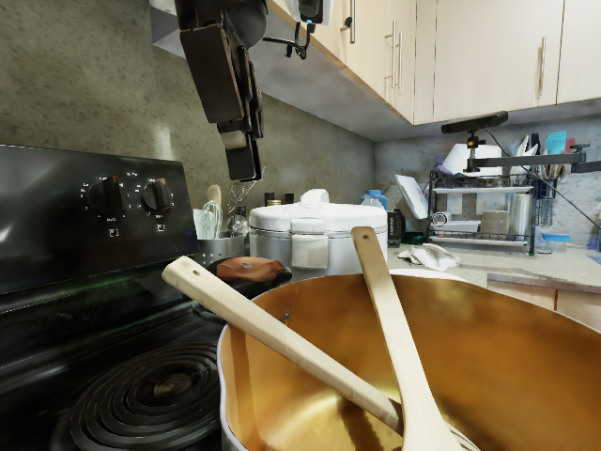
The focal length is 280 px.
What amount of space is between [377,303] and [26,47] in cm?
62.5

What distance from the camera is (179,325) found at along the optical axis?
492 millimetres

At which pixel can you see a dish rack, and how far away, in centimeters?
(485, 189), 120.1 centimeters

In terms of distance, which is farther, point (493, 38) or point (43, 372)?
point (493, 38)

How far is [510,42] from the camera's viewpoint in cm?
108.4

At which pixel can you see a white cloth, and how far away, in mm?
[424,252], 997 mm

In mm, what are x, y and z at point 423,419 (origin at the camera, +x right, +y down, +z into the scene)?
(80, 126, 179)

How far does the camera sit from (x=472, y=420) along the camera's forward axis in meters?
0.245

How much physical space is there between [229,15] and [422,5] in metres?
1.451

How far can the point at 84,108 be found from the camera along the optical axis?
1.599 ft

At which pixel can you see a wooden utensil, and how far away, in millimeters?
(220,298), 174 millimeters

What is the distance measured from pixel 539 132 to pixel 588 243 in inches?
21.56

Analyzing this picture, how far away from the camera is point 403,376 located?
198 millimetres

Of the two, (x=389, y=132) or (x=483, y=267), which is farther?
(x=389, y=132)

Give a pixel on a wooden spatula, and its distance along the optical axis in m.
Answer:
(382, 293), 0.252 m

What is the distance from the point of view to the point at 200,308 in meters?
0.545

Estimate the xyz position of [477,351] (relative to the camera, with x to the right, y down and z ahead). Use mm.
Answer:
(155, 110, 241)

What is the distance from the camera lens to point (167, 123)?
0.614 m

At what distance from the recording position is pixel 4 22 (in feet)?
1.324

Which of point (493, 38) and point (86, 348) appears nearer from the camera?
point (86, 348)

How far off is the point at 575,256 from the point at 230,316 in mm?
1472

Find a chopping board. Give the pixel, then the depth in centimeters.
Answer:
[408,185], 141.0 centimeters
